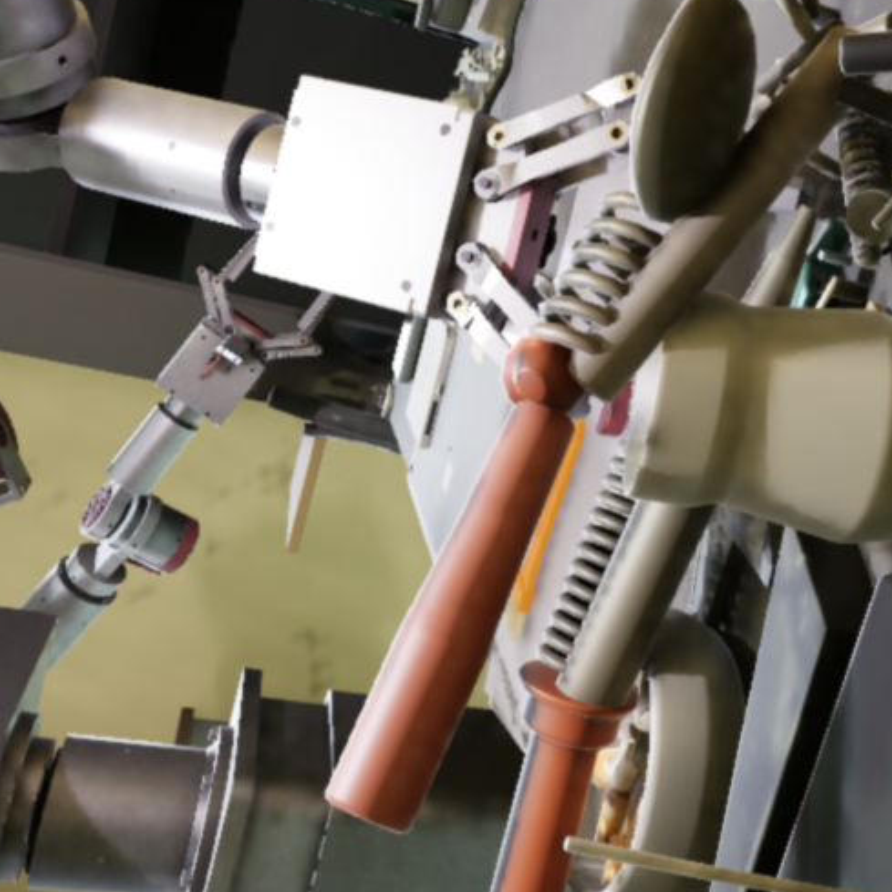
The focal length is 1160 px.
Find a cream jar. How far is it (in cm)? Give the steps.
Location: (790, 383)
Edge pixels: (770, 521), (806, 308)
Apparent size = √((806 - 770)² + (521 - 308)²) = 216 px
Actual size ≈ 5.9 cm
Depth = focal length × actual size / apparent size = 1160 × 5.9 / 216 = 31.7 cm
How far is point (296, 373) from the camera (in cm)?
147.5
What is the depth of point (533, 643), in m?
0.647
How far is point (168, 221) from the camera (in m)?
1.806
